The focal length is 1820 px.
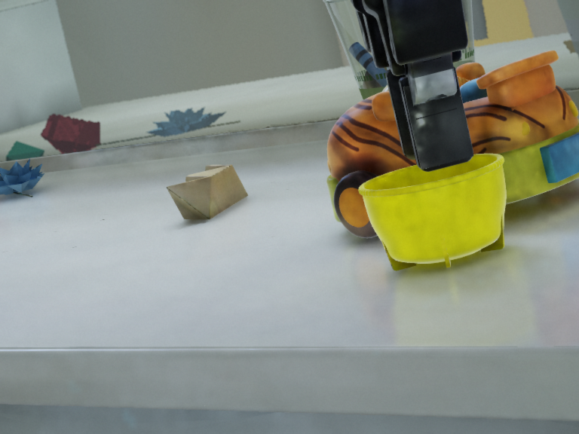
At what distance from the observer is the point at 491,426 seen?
24.18 inches

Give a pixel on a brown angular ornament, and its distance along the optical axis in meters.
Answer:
(212,197), 0.988 meters

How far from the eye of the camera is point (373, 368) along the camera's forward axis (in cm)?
61.1

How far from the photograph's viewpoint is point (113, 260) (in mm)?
922

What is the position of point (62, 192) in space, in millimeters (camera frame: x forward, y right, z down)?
(1273, -158, -17)

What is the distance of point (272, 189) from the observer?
1.05m

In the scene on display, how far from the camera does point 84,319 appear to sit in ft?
2.56

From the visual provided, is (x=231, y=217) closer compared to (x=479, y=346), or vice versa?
(x=479, y=346)

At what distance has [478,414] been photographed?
1.919 feet

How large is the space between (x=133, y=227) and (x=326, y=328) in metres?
0.38

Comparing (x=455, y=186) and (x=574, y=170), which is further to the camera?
(x=574, y=170)

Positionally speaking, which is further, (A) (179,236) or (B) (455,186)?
(A) (179,236)

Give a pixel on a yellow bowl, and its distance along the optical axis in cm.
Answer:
(432, 202), 70.1 cm

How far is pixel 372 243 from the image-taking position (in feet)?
2.63

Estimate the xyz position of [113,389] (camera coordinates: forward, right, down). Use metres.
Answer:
(0.709, -0.069, 0.067)

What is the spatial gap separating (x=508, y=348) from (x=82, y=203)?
0.65 meters

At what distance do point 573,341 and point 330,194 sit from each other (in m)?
0.29

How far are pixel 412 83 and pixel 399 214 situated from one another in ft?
0.18

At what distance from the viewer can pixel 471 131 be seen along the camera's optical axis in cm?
77.9
